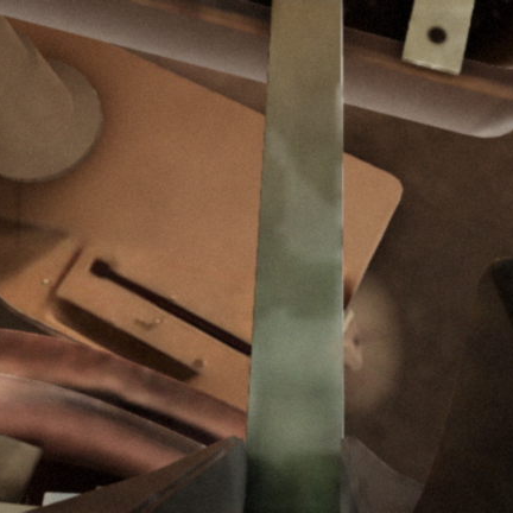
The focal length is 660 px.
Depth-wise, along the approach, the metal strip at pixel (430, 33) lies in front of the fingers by 5.3 in.
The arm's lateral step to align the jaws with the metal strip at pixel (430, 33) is 1.6 in right.
